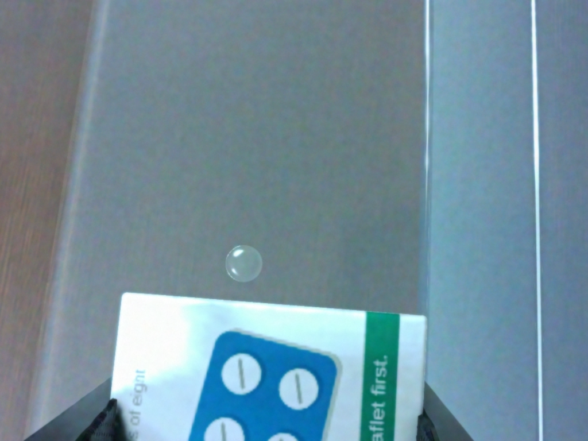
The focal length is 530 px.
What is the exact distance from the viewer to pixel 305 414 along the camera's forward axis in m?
0.08

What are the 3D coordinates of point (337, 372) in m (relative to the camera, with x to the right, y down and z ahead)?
(0.007, 0.024, 0.084)

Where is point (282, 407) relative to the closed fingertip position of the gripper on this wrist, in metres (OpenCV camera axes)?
(0.003, -0.007, -0.021)

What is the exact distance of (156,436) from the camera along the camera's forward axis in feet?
0.27

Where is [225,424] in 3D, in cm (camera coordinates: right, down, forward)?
(-1.1, 3.2, 8.2)

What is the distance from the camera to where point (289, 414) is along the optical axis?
3.23 inches

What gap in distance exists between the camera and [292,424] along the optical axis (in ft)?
0.27

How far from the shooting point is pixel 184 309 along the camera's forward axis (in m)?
0.09

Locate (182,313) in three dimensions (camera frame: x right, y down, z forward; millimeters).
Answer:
(-18, 15, 85)

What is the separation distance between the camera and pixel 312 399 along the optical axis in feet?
0.27

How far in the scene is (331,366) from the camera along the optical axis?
0.276ft

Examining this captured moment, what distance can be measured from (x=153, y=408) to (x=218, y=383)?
0.036 ft

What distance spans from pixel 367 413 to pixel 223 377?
2.3 cm

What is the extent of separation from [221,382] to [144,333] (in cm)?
1.5

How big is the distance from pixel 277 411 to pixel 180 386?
1.6 cm

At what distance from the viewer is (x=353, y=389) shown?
0.08 m

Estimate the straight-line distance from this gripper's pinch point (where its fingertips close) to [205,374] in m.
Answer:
0.03

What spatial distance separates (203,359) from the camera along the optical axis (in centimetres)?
8.4

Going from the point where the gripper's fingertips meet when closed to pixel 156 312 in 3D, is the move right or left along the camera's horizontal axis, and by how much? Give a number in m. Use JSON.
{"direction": "left", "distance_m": 0.017}
